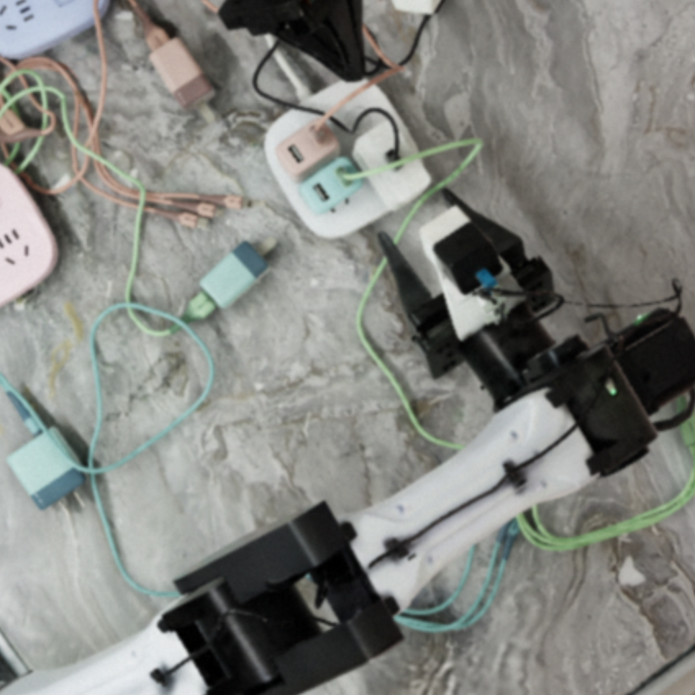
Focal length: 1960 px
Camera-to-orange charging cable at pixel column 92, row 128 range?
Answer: 1.36 m.
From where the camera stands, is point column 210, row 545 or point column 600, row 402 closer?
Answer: Looks like point column 600, row 402.
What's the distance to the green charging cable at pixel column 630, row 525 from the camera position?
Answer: It's about 1.43 m away.
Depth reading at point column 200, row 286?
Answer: Around 1.43 m.
